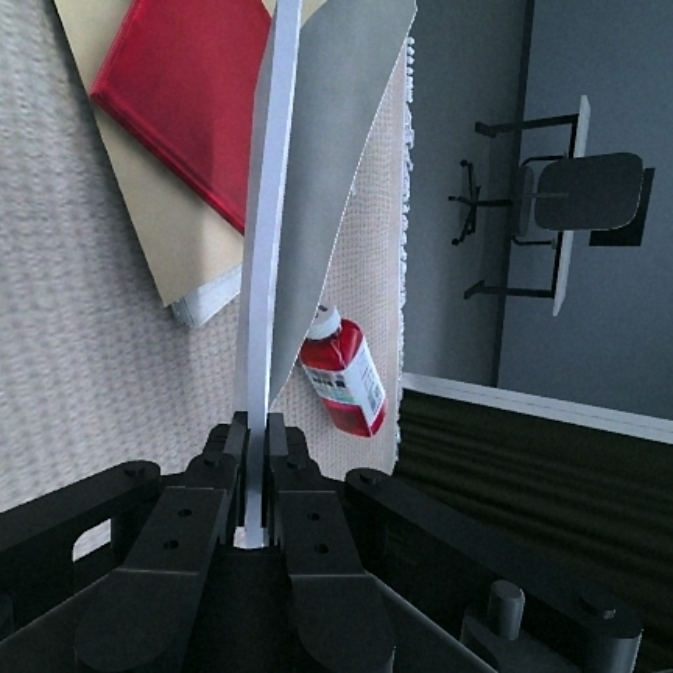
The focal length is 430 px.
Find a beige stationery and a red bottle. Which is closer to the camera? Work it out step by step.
Beige stationery: pixel (201, 256), depth ≈ 31.1 cm
Red bottle: pixel (340, 363), depth ≈ 42.5 cm
Depths: 31.1 < 42.5
Closer to the camera: beige stationery
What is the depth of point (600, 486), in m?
0.707
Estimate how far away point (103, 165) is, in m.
0.260
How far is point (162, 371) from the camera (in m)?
0.317
